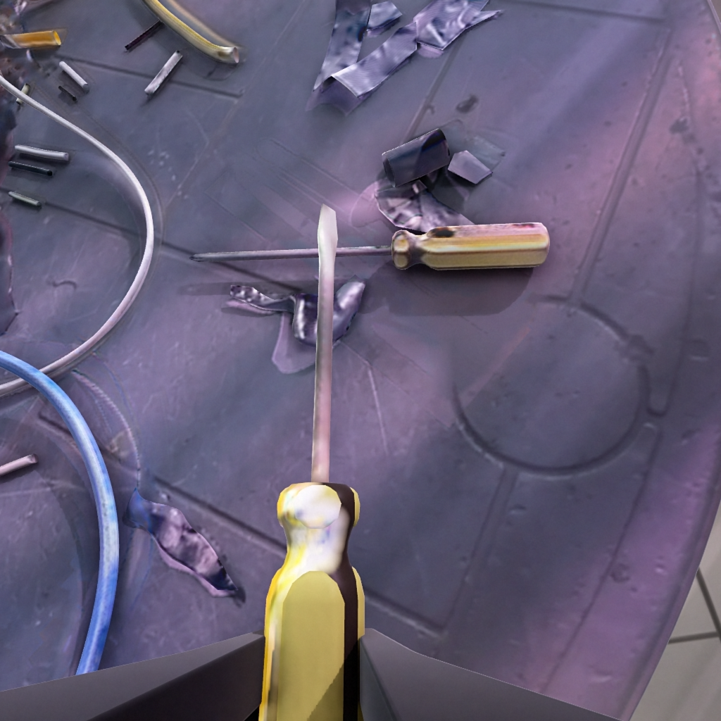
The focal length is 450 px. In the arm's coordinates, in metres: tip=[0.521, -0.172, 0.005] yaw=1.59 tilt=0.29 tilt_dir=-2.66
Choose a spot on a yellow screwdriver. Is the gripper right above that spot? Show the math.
Yellow screwdriver: at (484, 243)
Spot straight below the gripper: (367, 596)
Gap right in the picture ≈ 0.052 m
Gap up in the picture ≈ 0.135 m
Picture right, in the arm's axes = (cos(yaw), sin(yaw)) = (cos(1.59), sin(1.59)) = (-0.019, 1.000)
Picture up, in the arm's axes = (-sin(yaw), cos(yaw)) = (-1.000, -0.019)
Move = gap right × picture right + gap up × picture up = 0.052 × (-0.019, 1.000) + 0.135 × (-1.000, -0.019) = (-0.136, 0.049) m
New position = tip + move = (0.521, -0.172) + (-0.136, 0.049) = (0.385, -0.123) m
Distance to move = √((-0.136)² + 0.049²) = 0.145 m
Lined up (within 0.02 m)? 0.145 ≥ 0.02, so no
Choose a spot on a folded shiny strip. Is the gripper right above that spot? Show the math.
Folded shiny strip: at (355, 74)
Spot straight below the gripper: (367, 596)
Gap right in the picture ≈ -0.005 m
Gap up in the picture ≈ 0.257 m
Picture right, in the arm's axes = (cos(yaw), sin(yaw)) = (cos(1.59), sin(1.59)) = (-0.019, 1.000)
Picture up, in the arm's axes = (-sin(yaw), cos(yaw)) = (-1.000, -0.019)
Move = gap right × picture right + gap up × picture up = -0.005 × (-0.019, 1.000) + 0.257 × (-1.000, -0.019) = (-0.257, -0.010) m
New position = tip + move = (0.521, -0.172) + (-0.257, -0.010) = (0.264, -0.182) m
Distance to move = √((-0.257)² + (-0.010)²) = 0.257 m
Lined up (within 0.02 m)? 0.257 ≥ 0.02, so no
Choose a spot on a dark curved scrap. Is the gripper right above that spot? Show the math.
Dark curved scrap: at (426, 146)
Spot straight below the gripper: (367, 596)
Gap right in the picture ≈ 0.031 m
Gap up in the picture ≈ 0.190 m
Picture right, in the arm's axes = (cos(yaw), sin(yaw)) = (cos(1.59), sin(1.59)) = (-0.019, 1.000)
Picture up, in the arm's axes = (-sin(yaw), cos(yaw)) = (-1.000, -0.019)
Move = gap right × picture right + gap up × picture up = 0.031 × (-0.019, 1.000) + 0.190 × (-1.000, -0.019) = (-0.191, 0.027) m
New position = tip + move = (0.521, -0.172) + (-0.191, 0.027) = (0.330, -0.145) m
Distance to move = √((-0.191)² + 0.027²) = 0.193 m
Lined up (within 0.02 m)? 0.193 ≥ 0.02, so no
